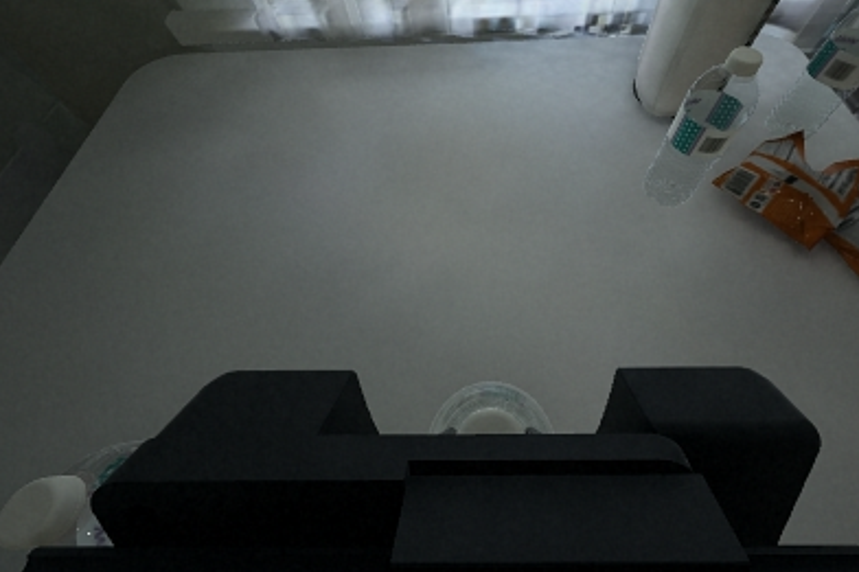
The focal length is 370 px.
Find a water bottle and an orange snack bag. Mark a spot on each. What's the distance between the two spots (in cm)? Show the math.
Water bottle: pixel (851, 38), depth ≈ 42.0 cm
Orange snack bag: pixel (763, 187), depth ≈ 45.1 cm
Difference across the image ≈ 18.1 cm
Depth difference = 45.1 - 42.0 = 3.1 cm
Total distance = sqrt(difference across the image^2 + depth difference^2) = sqrt(18.1^2 + 3.1^2) = 18.4 cm
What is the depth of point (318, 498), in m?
0.036
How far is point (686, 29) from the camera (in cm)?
46.1
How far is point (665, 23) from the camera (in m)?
0.490
